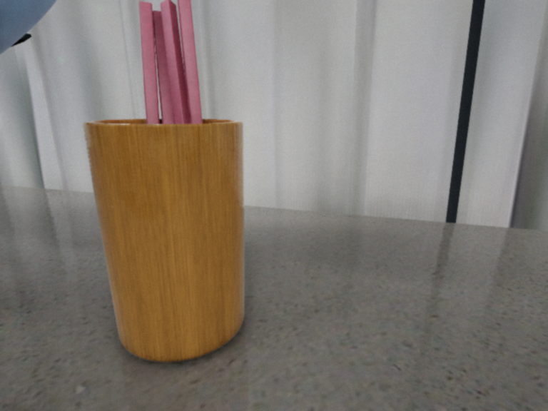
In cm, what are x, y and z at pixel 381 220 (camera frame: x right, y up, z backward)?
(13.7, -2.0, -41.5)

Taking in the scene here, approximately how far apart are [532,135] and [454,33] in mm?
159

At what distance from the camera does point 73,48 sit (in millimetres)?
539

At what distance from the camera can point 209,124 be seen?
0.153 metres

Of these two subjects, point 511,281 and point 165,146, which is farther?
point 511,281

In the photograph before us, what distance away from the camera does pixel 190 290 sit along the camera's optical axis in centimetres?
16.9

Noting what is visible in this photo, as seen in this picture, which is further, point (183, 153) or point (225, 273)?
point (225, 273)

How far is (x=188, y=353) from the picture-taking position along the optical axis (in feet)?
0.589

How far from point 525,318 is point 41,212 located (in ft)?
1.754

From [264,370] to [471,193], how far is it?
376mm

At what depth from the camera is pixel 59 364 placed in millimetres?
180

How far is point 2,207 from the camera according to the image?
1.497 feet

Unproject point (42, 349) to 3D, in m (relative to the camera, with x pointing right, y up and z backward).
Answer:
(-0.135, -0.084, -0.191)

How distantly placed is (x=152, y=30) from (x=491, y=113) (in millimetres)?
388

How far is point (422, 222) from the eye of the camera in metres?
0.408

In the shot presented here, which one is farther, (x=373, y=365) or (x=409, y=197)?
(x=409, y=197)

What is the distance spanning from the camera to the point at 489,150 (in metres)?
0.405
